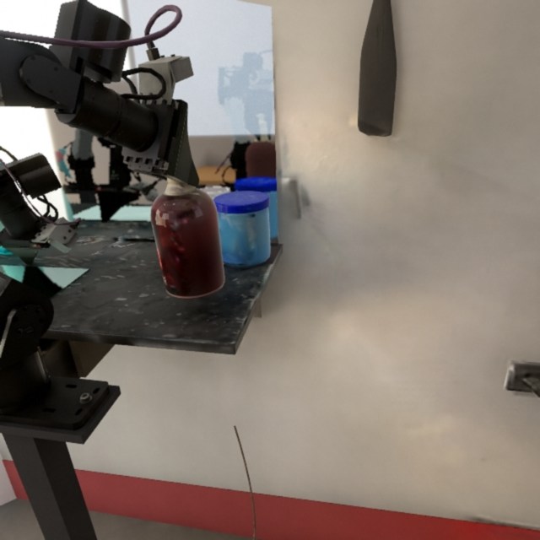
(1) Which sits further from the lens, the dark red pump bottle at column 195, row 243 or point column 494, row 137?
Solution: That's point column 494, row 137.
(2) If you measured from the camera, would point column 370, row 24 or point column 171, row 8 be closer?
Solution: Point column 171, row 8.
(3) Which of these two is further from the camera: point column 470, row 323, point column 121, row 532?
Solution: Point column 121, row 532.
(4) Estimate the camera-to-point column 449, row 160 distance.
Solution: It's about 83.0cm away.
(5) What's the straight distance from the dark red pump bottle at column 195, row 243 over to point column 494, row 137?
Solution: Straight line: 60.1cm.
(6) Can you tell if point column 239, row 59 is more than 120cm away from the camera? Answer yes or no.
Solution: no
